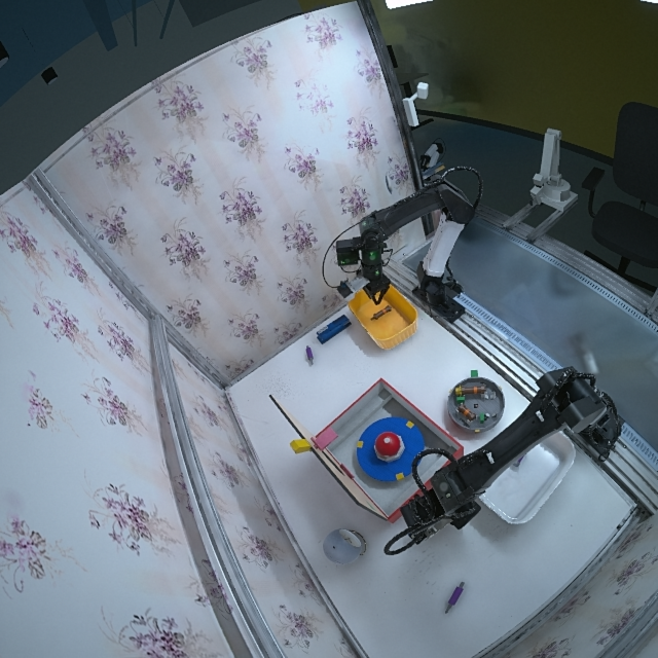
The camera is separated from the grey alarm clock located at <342, 539> by 66.0 cm.
The grey alarm clock located at <342, 539> lies at a distance from the ball located at <386, 444> of about 24.7 cm.
The depth of the blue stapler located at <345, 322> is 115.9 cm.
Of the two, the spot at pixel <85, 148> and the spot at pixel <311, 211>, the one nearest the camera is the spot at pixel <85, 148>.
The z-distance from the camera to the ball located at <386, 444> is 77.7 cm.
In camera coordinates, the spot at pixel <412, 374> has a depth of 97.2 cm.
The photo places the spot at pixel <643, 353> at a depth of 70.5 cm.
